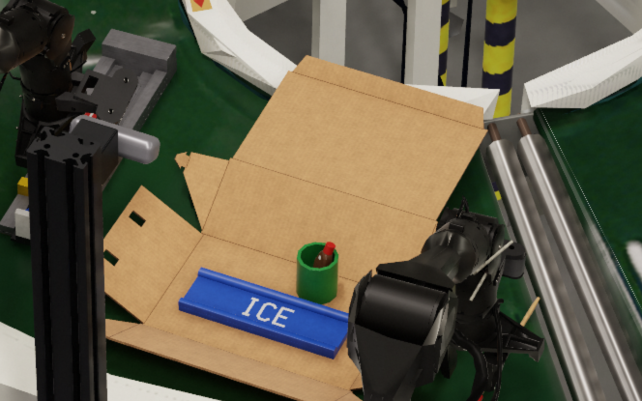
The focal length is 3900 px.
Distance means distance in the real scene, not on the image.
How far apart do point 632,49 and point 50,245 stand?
3.764 feet

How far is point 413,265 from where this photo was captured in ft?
12.666

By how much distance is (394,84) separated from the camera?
4.567 m

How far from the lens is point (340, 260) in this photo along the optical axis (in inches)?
174.60

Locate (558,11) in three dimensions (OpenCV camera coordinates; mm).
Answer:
(368, -294, 6048)

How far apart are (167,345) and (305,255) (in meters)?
0.200

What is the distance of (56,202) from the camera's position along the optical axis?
3708 millimetres

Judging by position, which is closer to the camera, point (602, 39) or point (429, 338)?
point (429, 338)

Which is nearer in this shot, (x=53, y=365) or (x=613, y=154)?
(x=53, y=365)

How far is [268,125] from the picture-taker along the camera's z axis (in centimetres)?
453.6

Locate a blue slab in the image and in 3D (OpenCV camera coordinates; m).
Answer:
(247, 305), at (-0.083, 0.118, 4.379)

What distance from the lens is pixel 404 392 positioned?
3819 millimetres

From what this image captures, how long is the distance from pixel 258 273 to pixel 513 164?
0.355 meters

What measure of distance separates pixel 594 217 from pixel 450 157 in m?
0.183

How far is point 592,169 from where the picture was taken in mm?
4575

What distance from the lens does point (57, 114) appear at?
14.340ft

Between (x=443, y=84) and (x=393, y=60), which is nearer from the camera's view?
(x=443, y=84)

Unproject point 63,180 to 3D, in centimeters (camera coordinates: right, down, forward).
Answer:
(-24.3, -1.9, 368.4)
